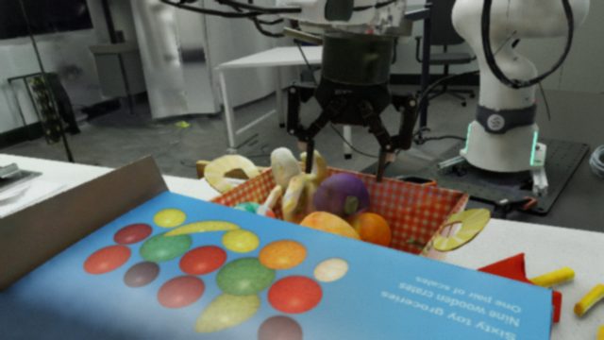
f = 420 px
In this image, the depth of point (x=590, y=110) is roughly 147 cm.
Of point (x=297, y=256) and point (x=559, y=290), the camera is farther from point (x=559, y=290).
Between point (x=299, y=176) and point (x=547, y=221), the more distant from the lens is point (x=547, y=221).
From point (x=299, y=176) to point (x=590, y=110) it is 139 cm.
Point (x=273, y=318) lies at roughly 21 cm from the camera.
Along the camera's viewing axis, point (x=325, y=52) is 43 cm out.
